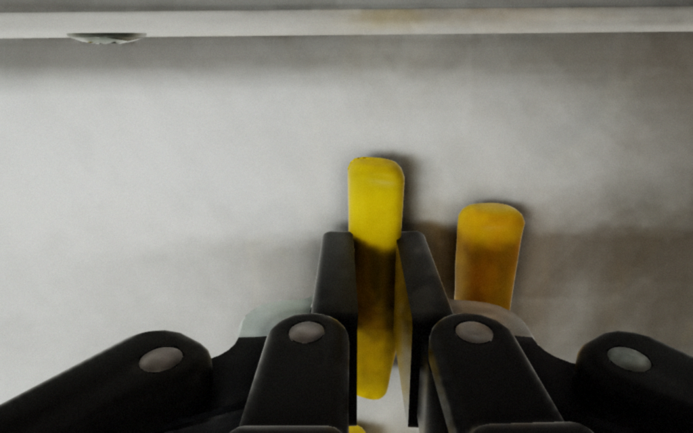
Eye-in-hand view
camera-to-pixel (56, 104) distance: 11.0cm.
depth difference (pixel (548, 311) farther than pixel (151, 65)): 2.1cm.
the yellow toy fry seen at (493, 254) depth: 11.0cm.
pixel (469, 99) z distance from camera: 11.1cm.
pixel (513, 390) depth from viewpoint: 5.8cm.
